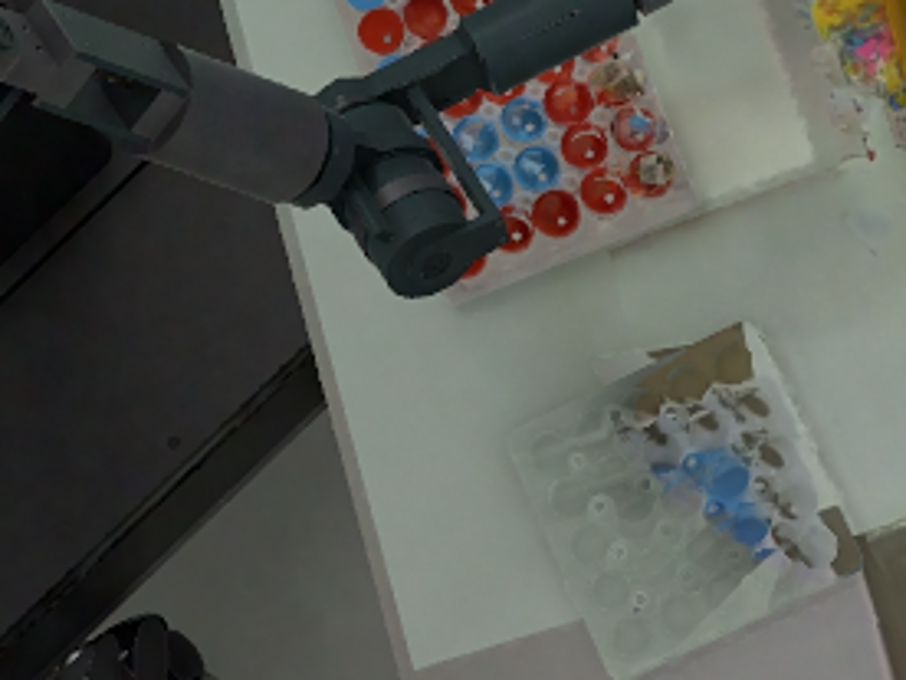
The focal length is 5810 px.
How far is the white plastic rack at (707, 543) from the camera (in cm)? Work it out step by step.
Physical size ≈ 17.2 cm
Edge pixels: (558, 560), (810, 441)
Size in the image = √((810 − 558)² + (560 − 441)²) = 279 px
Depth = focal length × physical size ÷ size in the image = 5810 × 17.2 ÷ 279 = 358.2 cm
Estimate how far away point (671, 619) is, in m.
3.570
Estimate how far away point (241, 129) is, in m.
3.257
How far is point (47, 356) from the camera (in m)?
4.228
